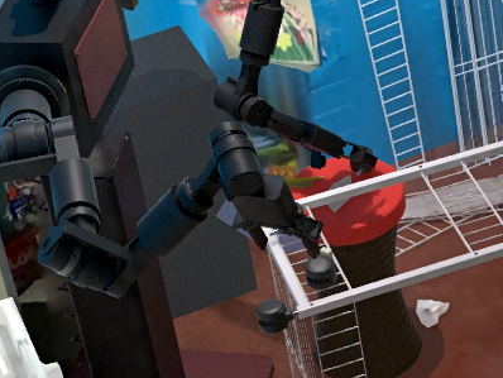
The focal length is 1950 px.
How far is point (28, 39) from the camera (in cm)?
360.7
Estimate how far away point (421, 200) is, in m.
4.797
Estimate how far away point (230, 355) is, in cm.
446.6
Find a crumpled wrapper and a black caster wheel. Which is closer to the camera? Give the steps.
Crumpled wrapper: at (435, 307), depth ~ 448.9 cm
Black caster wheel: at (319, 268), depth ~ 334.4 cm
Compare the depths: 334.4 < 448.9
Closer: black caster wheel
